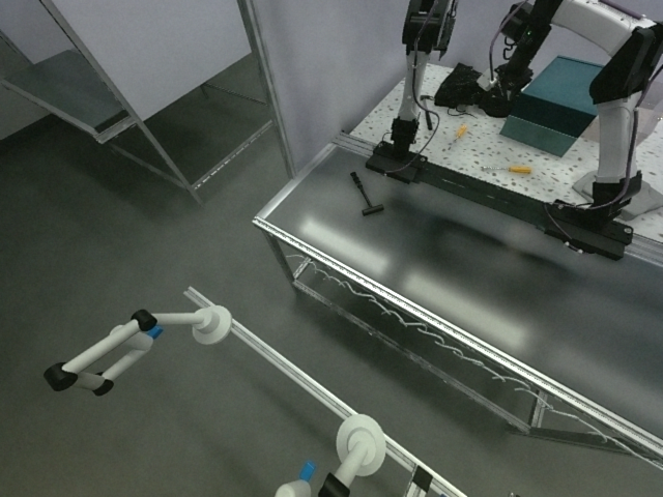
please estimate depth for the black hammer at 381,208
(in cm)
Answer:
84.1 cm.
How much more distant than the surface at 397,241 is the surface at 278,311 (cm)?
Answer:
72.9 cm.
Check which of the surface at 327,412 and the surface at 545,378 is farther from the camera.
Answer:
The surface at 327,412.
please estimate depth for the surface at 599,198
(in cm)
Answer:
66.7 cm.
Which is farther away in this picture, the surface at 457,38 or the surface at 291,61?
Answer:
The surface at 457,38.
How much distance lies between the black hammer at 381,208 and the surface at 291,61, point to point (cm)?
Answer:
49.9 cm.
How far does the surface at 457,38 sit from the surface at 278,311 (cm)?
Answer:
169.0 cm.
